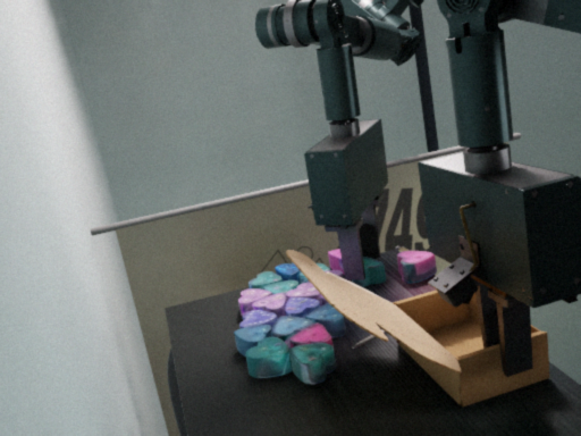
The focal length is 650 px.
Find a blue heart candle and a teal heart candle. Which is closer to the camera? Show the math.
Blue heart candle: at (244, 344), depth: about 66.8 cm
Teal heart candle: at (306, 366), depth: about 60.1 cm
Compare the depths: 60.1 < 66.8
Closer to the camera: teal heart candle
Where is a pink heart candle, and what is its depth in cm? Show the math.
Location: (417, 270)
Edge pixels: (398, 267), (436, 267)
Size in pixels = 436 - 398 = 38 px
Real size: about 4.8 cm
Depth = focal length * real size / size in pixels = 650 * 4.8 / 38 = 82.1 cm
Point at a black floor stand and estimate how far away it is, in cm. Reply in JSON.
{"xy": [415, 19], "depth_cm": 137.2}
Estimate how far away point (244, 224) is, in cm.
93.6
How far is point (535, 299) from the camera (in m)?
0.439
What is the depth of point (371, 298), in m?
0.602
